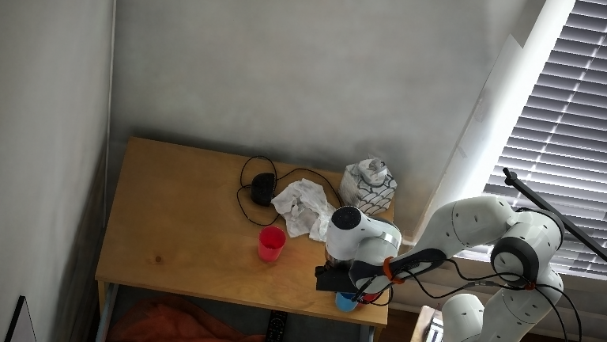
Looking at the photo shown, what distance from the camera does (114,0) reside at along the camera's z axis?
281.4cm

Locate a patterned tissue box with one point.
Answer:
[360,177]

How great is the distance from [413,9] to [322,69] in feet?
1.11

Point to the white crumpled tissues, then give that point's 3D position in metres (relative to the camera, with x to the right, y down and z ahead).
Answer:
[309,207], at (0.017, 0.102, 3.086)

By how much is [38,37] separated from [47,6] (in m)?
0.06

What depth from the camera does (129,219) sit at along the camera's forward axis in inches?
119.76

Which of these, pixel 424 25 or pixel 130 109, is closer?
pixel 424 25

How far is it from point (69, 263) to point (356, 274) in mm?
919

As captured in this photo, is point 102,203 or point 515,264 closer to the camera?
point 515,264

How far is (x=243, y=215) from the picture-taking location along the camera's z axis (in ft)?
10.21

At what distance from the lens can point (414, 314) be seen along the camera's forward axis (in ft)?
12.74

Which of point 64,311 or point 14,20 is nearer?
point 14,20

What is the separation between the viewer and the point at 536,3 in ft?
8.76

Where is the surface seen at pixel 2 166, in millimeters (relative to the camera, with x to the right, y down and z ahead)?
(-524, -8, 1894)

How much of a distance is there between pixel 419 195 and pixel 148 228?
0.86 metres

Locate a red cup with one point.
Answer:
[272,236]

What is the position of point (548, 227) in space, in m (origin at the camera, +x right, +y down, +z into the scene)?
(0.532, 0.123, 2.364)

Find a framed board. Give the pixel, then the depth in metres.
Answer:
[19, 325], 2.319 metres

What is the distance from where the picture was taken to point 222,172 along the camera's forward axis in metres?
3.19

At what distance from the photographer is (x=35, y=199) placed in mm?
2279

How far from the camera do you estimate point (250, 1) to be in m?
2.78
